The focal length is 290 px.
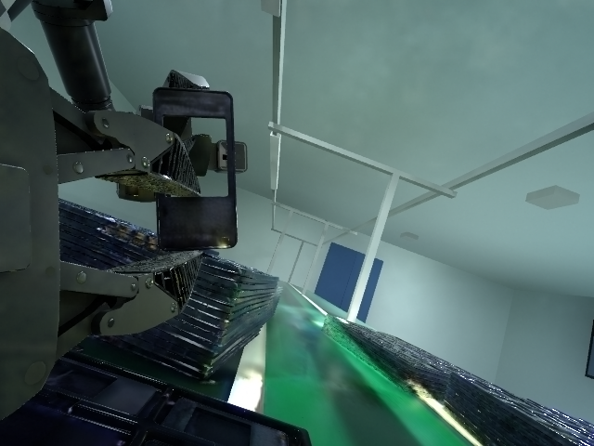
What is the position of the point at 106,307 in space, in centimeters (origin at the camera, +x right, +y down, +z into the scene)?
(-7.1, 3.1, 10.7)

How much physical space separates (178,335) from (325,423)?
24.0cm

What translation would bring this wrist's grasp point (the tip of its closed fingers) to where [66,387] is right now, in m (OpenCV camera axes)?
(-0.116, 0.132, 0.034)

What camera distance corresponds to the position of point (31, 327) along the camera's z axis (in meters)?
0.063

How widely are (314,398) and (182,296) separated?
42.4 cm

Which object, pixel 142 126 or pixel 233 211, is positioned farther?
pixel 233 211

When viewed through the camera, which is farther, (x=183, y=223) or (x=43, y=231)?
(x=183, y=223)

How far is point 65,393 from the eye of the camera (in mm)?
219

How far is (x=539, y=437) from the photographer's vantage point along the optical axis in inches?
17.04

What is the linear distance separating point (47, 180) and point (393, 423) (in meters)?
0.602

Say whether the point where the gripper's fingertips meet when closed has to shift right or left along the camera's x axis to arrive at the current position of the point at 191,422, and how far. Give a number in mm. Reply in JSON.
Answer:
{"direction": "left", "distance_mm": 21}

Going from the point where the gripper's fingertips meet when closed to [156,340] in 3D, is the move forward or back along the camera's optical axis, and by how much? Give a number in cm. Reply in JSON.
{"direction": "forward", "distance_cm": 20.3}

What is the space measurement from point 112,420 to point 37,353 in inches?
7.83

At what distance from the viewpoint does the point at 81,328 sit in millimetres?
96

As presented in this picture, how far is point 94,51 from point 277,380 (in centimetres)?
71.2

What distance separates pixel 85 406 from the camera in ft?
0.687

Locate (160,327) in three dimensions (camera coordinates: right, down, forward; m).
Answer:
(-0.191, 0.146, 0.404)

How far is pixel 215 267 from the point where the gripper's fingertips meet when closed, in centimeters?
24.0

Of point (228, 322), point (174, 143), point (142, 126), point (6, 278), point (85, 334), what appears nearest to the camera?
point (6, 278)

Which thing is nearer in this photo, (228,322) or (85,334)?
(85,334)

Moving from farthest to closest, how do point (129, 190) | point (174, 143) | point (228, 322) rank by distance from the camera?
1. point (129, 190)
2. point (228, 322)
3. point (174, 143)

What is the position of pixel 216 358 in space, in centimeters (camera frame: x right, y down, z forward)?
(-11.6, 19.4, 41.6)

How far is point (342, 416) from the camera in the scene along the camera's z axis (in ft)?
1.477

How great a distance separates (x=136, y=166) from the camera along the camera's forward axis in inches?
4.71

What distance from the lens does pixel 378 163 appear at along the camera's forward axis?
1.639m

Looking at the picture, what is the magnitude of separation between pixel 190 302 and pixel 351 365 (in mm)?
569

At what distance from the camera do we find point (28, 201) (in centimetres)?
6.1
